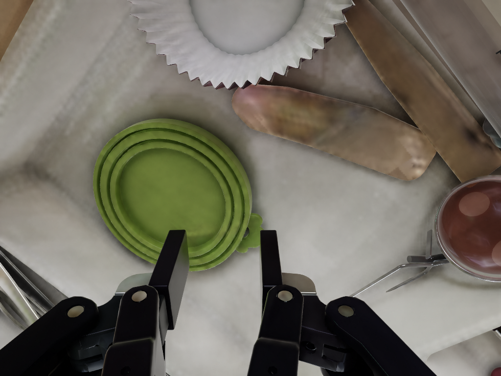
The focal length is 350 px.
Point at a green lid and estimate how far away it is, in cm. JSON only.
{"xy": [166, 167], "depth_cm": 19.8}
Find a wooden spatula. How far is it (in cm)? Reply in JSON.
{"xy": [367, 28], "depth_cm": 15.0}
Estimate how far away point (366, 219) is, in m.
0.194
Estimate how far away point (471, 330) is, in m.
0.158
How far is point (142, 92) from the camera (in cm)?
18.4
